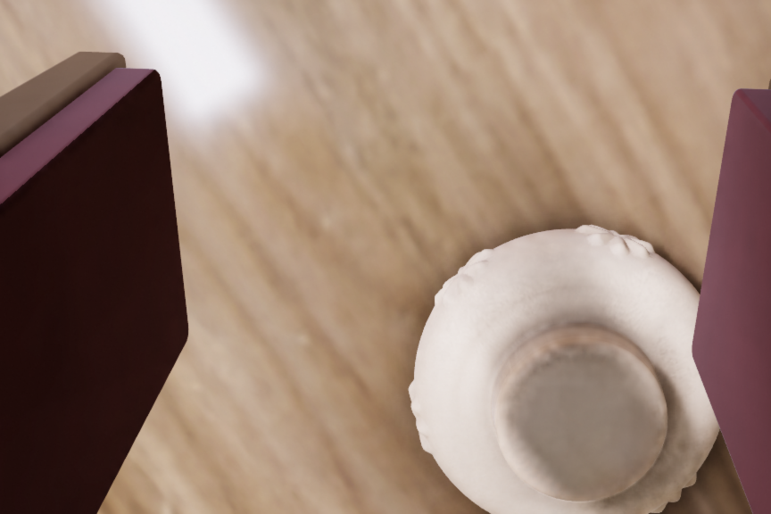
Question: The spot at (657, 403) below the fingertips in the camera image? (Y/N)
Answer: Y

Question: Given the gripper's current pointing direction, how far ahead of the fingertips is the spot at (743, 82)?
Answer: 84 mm

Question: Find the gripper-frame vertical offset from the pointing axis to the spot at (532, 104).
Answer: down by 16 mm

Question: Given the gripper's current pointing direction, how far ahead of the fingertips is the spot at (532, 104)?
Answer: 83 mm

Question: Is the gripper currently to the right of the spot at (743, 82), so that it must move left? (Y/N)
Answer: N

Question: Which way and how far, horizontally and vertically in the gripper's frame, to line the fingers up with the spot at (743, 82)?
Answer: right by 47 mm; down by 13 mm

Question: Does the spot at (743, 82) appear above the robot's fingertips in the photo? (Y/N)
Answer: Y

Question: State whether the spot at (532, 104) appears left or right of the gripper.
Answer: right

